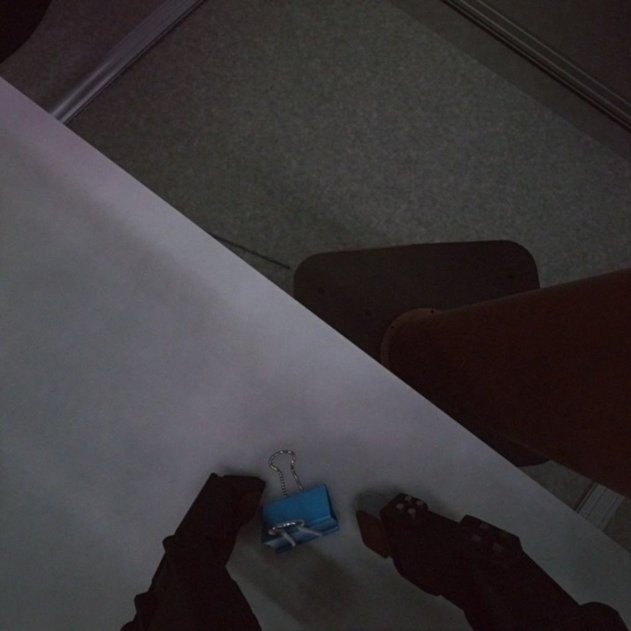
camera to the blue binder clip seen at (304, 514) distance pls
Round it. 0.15 m
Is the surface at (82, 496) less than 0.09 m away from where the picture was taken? no
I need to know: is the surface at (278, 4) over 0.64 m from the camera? yes
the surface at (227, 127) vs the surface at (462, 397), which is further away the surface at (227, 127)
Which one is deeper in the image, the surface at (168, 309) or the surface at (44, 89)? the surface at (44, 89)
